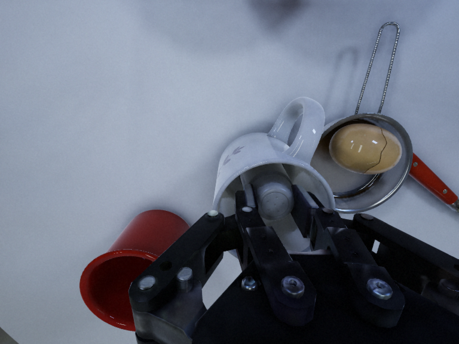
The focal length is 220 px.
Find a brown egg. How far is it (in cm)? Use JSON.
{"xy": [395, 147], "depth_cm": 18.4}
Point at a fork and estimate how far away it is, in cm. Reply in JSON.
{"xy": [419, 171], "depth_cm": 22.3}
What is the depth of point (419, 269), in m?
0.090
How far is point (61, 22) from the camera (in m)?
0.190
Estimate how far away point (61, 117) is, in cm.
21.8
